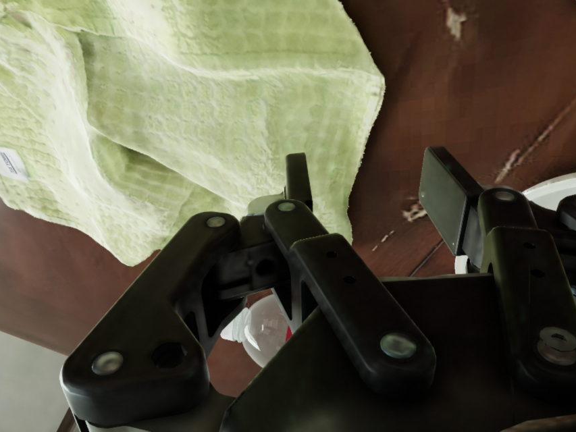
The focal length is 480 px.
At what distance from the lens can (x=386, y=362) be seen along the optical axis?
0.238 ft

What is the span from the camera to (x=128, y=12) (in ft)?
0.707

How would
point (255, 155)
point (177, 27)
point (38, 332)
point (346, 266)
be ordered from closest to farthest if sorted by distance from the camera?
point (346, 266) → point (177, 27) → point (255, 155) → point (38, 332)

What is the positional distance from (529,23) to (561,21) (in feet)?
0.040

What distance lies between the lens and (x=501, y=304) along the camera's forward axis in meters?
0.089

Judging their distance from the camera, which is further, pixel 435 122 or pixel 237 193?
pixel 237 193

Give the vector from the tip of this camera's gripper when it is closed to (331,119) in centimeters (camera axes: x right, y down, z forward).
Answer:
(-0.3, -3.7, 9.1)

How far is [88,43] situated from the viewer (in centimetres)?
24.8

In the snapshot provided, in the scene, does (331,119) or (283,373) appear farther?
(331,119)

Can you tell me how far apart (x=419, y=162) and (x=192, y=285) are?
0.662ft

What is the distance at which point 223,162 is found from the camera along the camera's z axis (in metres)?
0.267

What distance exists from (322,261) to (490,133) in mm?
190

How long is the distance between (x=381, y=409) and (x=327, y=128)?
209 millimetres

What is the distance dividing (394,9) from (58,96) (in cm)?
20.0

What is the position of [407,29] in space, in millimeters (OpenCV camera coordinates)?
(55, -86, 221)

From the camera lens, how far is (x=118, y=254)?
37.7 cm

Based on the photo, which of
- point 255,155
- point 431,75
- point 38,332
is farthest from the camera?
point 38,332

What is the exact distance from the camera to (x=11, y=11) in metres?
0.234

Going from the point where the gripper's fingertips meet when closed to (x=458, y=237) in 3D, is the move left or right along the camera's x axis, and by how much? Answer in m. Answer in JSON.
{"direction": "right", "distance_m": 0.023}

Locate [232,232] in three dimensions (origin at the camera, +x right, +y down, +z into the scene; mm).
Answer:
(-14, 4, 116)

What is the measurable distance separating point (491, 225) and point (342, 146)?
6.56 inches

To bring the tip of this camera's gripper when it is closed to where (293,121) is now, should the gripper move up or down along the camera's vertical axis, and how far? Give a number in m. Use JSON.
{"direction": "up", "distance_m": 0.035}

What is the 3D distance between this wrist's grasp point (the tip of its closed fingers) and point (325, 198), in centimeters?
11.5

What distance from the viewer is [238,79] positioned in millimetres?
236

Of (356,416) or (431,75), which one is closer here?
(356,416)

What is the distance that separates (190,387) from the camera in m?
0.079

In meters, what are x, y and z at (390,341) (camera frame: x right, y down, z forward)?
(0.016, 0.020, 0.075)
